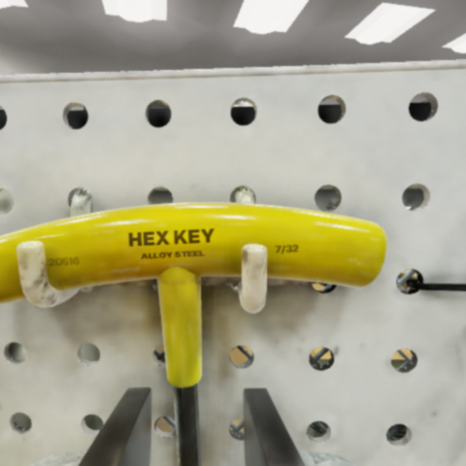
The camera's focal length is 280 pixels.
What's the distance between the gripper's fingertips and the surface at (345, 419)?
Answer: About 48 millimeters.
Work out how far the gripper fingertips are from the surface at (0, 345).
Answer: About 70 millimeters.
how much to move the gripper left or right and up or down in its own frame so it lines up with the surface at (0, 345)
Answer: 67 millimeters left / 20 millimeters up.
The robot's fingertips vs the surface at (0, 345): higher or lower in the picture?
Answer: Lower.
